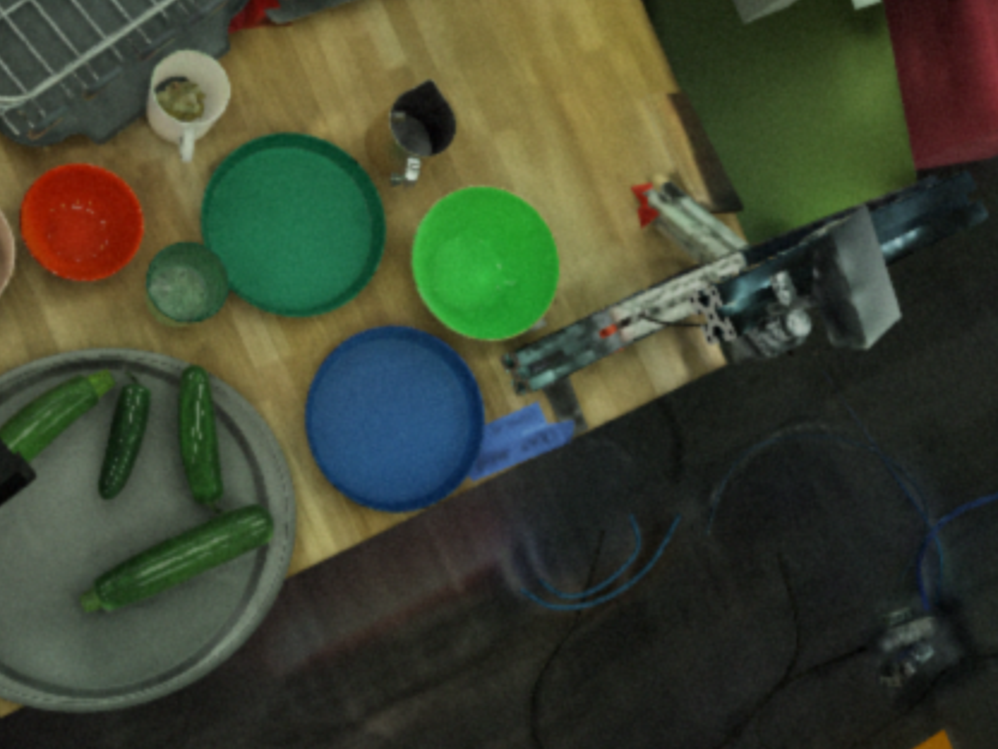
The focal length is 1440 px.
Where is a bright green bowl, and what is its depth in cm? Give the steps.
Pixel: (500, 246)
Opposite edges: (429, 206), (542, 319)
Apparent size = √((542 − 429)² + (319 − 206)²) = 160 px
Actual size ≈ 15.9 cm
Distance = focal length × actual size / apparent size = 1440 × 15.9 / 160 = 143.1 cm
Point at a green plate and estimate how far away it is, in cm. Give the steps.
Pixel: (286, 260)
Opposite edges: (247, 141), (342, 306)
Apparent size = √((342 − 247)² + (306 − 141)²) = 190 px
Actual size ≈ 18.8 cm
Distance = focal length × actual size / apparent size = 1440 × 18.8 / 190 = 142.5 cm
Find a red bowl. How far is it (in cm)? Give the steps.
Pixel: (80, 210)
Opposite edges: (19, 222), (143, 222)
Apparent size = 143 − 19 = 124 px
Actual size ≈ 11.0 cm
Distance = focal length × actual size / apparent size = 1440 × 11.0 / 124 = 127.7 cm
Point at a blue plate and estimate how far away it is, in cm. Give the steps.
Pixel: (404, 390)
Opposite edges: (394, 326), (394, 513)
Apparent size = 513 − 326 = 187 px
Actual size ≈ 18.6 cm
Distance = focal length × actual size / apparent size = 1440 × 18.6 / 187 = 143.2 cm
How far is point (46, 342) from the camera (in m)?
1.343
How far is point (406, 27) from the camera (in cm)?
151.2
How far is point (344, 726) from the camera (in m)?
2.101
